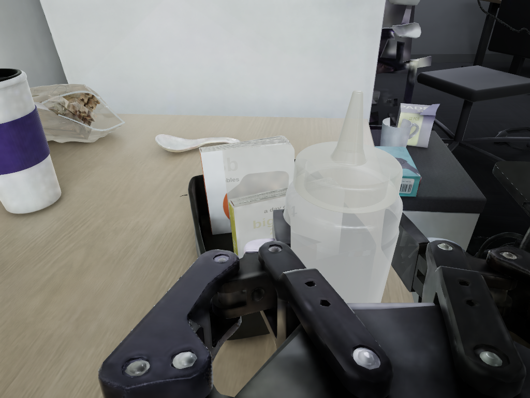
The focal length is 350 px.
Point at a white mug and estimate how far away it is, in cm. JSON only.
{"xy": [399, 134], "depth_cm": 88.4}
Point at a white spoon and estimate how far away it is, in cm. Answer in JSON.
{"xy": [163, 142], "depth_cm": 59.1}
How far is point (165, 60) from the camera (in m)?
0.771
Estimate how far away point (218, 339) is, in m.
0.114
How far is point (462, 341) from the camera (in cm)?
7.6
